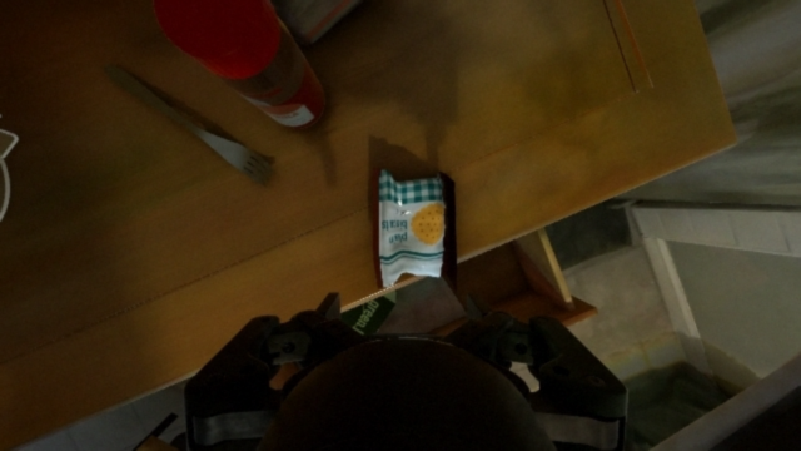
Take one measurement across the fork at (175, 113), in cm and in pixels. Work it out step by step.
True size ≈ 17.9 cm
Opposite edges: (104, 66), (271, 177)
Size in the image = √((271 - 104)² + (177 - 66)²) = 201 px
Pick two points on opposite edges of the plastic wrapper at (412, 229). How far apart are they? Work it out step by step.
True size ≈ 7.7 cm
Opposite edges: (372, 229), (455, 229)
Size in the image = 455 - 372 = 83 px
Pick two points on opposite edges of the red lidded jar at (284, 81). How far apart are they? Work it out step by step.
True size ≈ 4.8 cm
Opposite edges: (258, 107), (306, 60)
Size in the image = √((306 - 258)² + (107 - 60)²) = 67 px
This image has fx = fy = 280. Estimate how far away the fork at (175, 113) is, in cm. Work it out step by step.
Depth = focal length · true size / size in the image = 280 · 17.9 / 201 = 24.9 cm
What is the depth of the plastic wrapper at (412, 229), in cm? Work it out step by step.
Depth = focal length · true size / size in the image = 280 · 7.7 / 83 = 26.0 cm
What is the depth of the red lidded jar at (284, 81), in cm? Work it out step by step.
Depth = focal length · true size / size in the image = 280 · 4.8 / 67 = 20.1 cm
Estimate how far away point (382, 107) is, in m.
0.264
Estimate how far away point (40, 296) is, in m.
0.268
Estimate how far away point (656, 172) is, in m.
0.276
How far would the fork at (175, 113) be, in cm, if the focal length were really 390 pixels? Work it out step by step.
Depth = focal length · true size / size in the image = 390 · 17.9 / 201 = 34.7 cm
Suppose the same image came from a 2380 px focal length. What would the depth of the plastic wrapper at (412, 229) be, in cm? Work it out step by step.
Depth = focal length · true size / size in the image = 2380 · 7.7 / 83 = 220.8 cm
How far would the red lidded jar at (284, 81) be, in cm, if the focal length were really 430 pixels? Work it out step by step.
Depth = focal length · true size / size in the image = 430 · 4.8 / 67 = 30.8 cm
